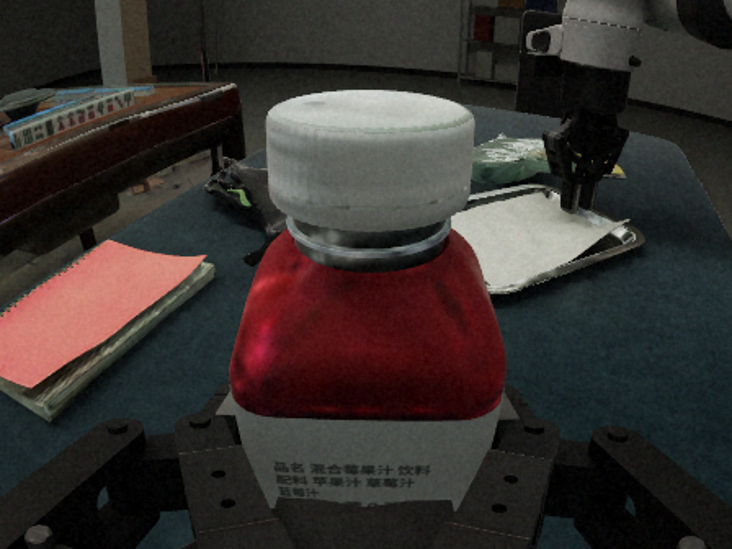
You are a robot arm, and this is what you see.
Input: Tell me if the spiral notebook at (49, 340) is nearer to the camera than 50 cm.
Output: Yes.
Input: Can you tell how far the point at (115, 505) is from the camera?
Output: It's roughly 10.1 cm from the lens.
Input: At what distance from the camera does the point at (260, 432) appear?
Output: 10.3 cm.
